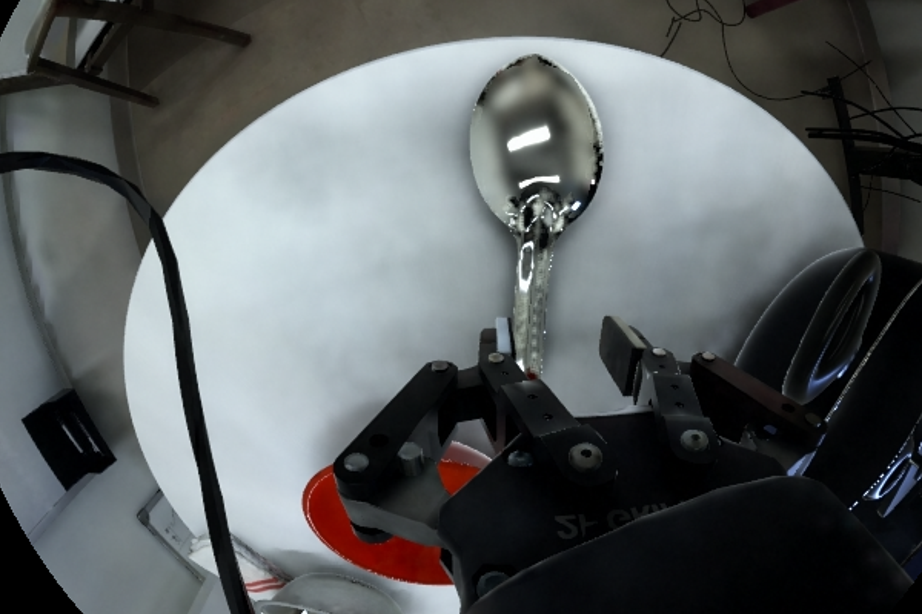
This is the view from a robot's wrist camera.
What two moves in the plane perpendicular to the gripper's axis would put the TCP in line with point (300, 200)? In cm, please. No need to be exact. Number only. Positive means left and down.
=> 14, -6
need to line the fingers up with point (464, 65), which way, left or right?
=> left
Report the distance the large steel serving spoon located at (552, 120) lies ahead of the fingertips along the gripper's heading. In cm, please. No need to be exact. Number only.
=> 2
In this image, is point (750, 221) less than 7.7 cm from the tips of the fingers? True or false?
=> false
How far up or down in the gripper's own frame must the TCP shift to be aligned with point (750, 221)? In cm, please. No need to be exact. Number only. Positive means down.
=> -5
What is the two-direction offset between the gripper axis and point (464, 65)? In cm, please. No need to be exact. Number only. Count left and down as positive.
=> 4, -13
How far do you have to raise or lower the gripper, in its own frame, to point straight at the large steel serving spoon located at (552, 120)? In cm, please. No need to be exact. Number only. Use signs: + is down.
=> -10
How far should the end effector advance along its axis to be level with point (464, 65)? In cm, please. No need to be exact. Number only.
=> 4
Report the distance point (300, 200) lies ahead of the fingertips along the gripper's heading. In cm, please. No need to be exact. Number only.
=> 4
